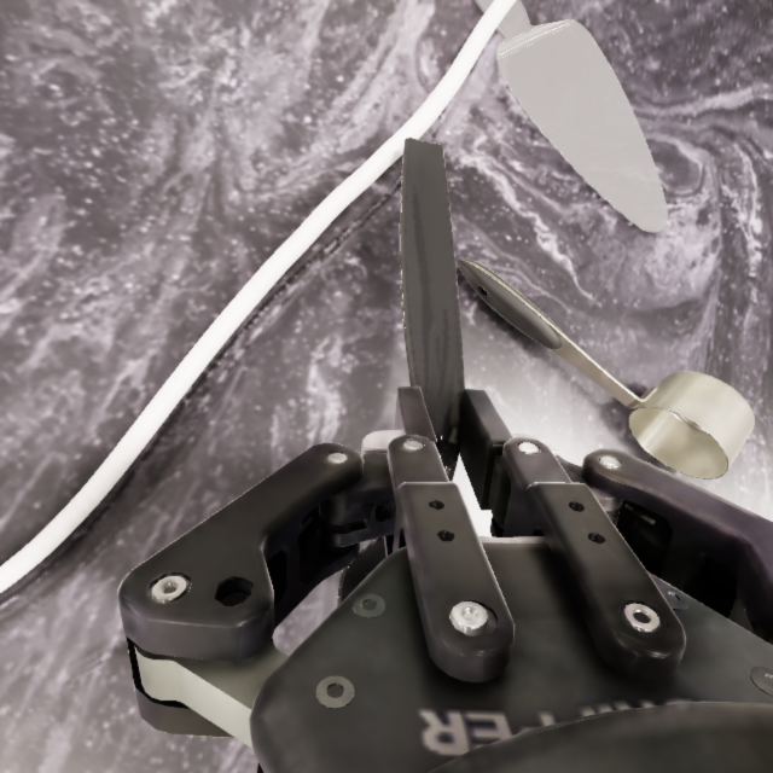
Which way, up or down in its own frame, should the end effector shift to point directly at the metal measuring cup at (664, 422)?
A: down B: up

A: down

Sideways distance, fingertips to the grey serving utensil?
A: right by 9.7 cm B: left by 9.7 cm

A: right by 9.7 cm

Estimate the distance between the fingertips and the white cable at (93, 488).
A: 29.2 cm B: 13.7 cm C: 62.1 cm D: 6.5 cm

B: 13.7 cm

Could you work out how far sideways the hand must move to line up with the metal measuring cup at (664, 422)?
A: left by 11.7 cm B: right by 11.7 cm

B: right by 11.7 cm

